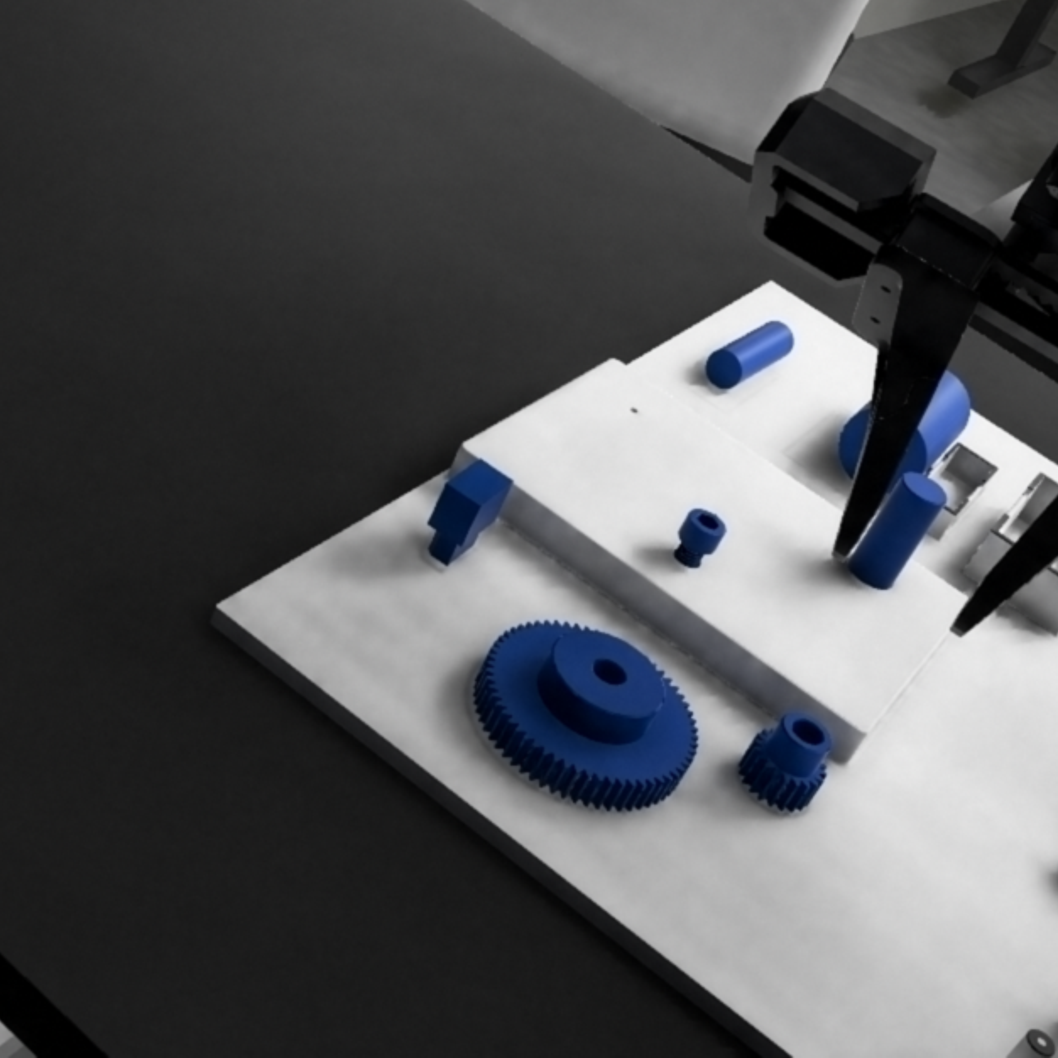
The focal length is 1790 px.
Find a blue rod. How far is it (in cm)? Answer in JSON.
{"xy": [769, 343], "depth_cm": 69.3}
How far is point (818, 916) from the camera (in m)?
0.466
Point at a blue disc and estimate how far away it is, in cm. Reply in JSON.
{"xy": [555, 680], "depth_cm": 47.2}
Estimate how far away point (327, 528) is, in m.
0.529
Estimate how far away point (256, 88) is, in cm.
74.9
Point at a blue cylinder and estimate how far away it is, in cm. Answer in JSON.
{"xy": [913, 490], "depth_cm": 56.2}
